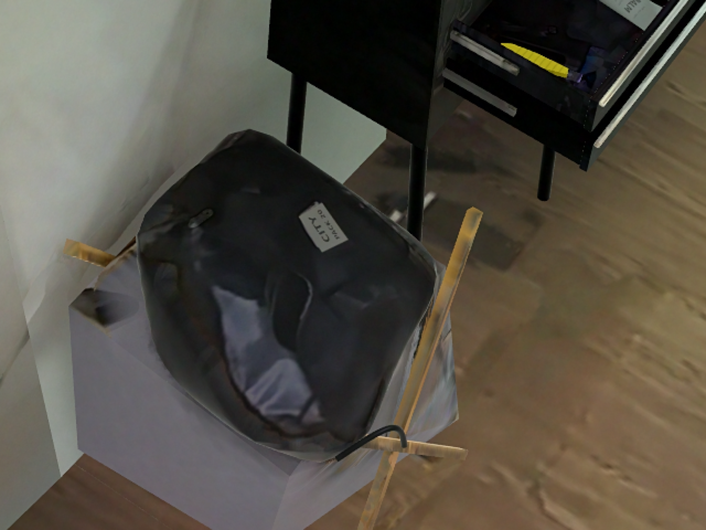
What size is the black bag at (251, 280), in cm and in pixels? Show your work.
Physical span ≈ 37.3 cm
Opposite edges: (150, 208), (391, 380)
Apparent span = √((391 − 150)² + (380 − 208)²) = 296 px
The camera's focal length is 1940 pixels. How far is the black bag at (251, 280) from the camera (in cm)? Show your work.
Depth = focal length × physical span / apparent span = 1940 × 37.3 / 296 = 244.5 cm
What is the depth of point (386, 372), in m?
2.338
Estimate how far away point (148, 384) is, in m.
2.442
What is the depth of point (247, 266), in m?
2.351
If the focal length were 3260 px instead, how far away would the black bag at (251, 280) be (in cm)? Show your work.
Depth = focal length × physical span / apparent span = 3260 × 37.3 / 296 = 410.8 cm
